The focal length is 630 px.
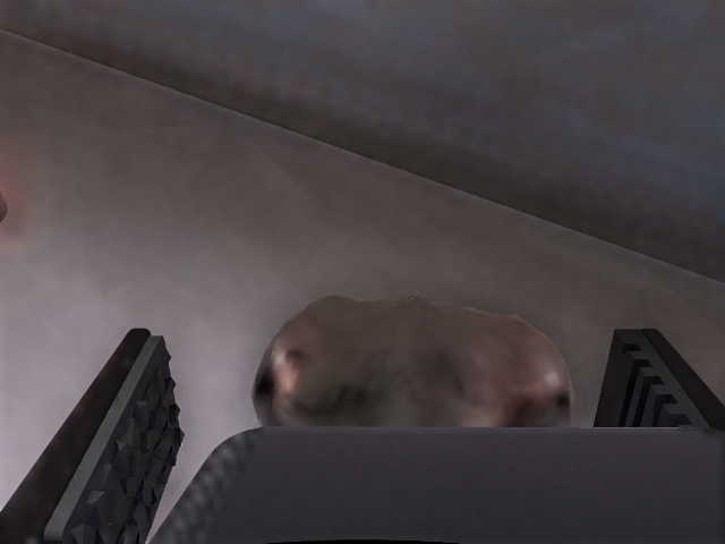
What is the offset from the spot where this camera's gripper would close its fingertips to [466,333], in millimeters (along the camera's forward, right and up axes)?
(-6, 11, 10)

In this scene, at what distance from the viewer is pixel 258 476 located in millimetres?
21

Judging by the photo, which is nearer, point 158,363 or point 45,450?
point 45,450

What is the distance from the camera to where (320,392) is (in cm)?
9.3

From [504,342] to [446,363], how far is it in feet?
0.044

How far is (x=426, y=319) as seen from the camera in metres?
0.098

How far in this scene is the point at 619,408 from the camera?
9.7cm

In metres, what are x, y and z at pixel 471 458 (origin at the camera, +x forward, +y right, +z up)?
(0.023, 0.004, -0.007)

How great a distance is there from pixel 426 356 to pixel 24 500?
5.4 cm

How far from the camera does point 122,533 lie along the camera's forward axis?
0.080 m

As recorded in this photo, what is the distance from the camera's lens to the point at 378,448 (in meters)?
0.024

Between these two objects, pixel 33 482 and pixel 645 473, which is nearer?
pixel 645 473

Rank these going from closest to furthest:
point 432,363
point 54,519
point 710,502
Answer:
point 710,502 → point 54,519 → point 432,363

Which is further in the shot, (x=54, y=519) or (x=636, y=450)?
(x=54, y=519)

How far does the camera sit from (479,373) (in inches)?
3.73

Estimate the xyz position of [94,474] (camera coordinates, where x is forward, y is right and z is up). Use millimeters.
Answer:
(74, -31, -24)

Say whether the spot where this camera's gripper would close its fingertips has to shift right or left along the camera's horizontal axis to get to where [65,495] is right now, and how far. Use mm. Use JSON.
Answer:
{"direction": "left", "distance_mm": 38}

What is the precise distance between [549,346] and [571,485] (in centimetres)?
9.0

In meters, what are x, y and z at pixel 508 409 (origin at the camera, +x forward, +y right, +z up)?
(0.095, 0.022, -0.021)

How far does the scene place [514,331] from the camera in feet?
0.339

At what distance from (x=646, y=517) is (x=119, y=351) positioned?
0.287 feet

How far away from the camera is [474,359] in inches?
3.77

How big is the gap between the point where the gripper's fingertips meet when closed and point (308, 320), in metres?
0.018

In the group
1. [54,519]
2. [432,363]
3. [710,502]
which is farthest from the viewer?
[432,363]

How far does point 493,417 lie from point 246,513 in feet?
0.260

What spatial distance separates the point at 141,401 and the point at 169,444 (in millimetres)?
17
